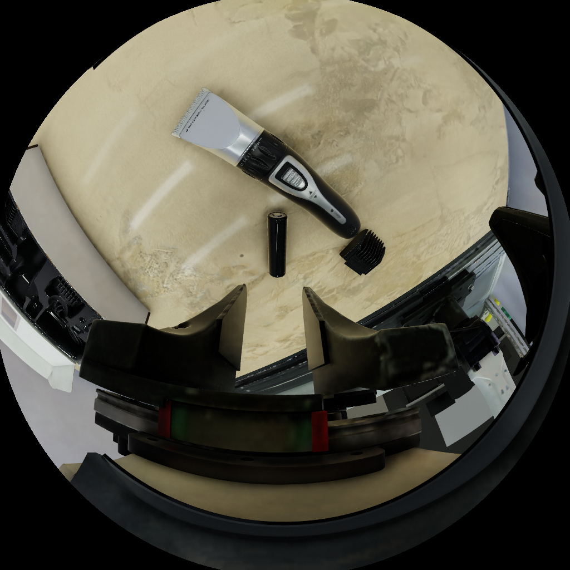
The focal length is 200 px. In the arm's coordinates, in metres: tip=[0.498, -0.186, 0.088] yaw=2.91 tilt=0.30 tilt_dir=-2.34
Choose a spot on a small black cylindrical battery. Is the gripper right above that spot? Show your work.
Small black cylindrical battery: pixel (278, 253)
Going straight down, the gripper lands at: (264, 239)
Offset right in the image ≈ 0.012 m
Offset up in the image ≈ -0.006 m
Image right, in the arm's axes = (cos(yaw), sin(yaw)) = (cos(2.91), sin(2.91)) = (-0.973, 0.230)
Image up, in the arm's axes = (-sin(yaw), cos(yaw)) = (-0.230, -0.973)
Move = offset right × image right + offset up × image up = 0.012 × (-0.973, 0.230) + (-0.006) × (-0.230, -0.973) = (-0.010, 0.009) m
Goal = tip + move = (0.498, -0.186) + (-0.010, 0.009) = (0.488, -0.177) m
Length of the move = √((-0.010)² + 0.009²) = 0.013 m
Lined up (within 0.02 m)? 0.013 < 0.02, so yes
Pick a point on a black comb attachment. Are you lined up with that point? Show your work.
Black comb attachment: pixel (373, 257)
Going straight down, the gripper lands at: (264, 239)
Offset right in the image ≈ 0.122 m
Offset up in the image ≈ -0.022 m
Image right, in the arm's axes = (cos(yaw), sin(yaw)) = (cos(2.91), sin(2.91)) = (-0.973, 0.230)
Image up, in the arm's axes = (-sin(yaw), cos(yaw)) = (-0.230, -0.973)
Move = offset right × image right + offset up × image up = 0.122 × (-0.973, 0.230) + (-0.022) × (-0.230, -0.973) = (-0.114, 0.049) m
Goal = tip + move = (0.498, -0.186) + (-0.114, 0.049) = (0.384, -0.137) m
Length of the move = √((-0.114)² + 0.049²) = 0.124 m
Lined up (within 0.02 m)? 0.124 ≥ 0.02, so no
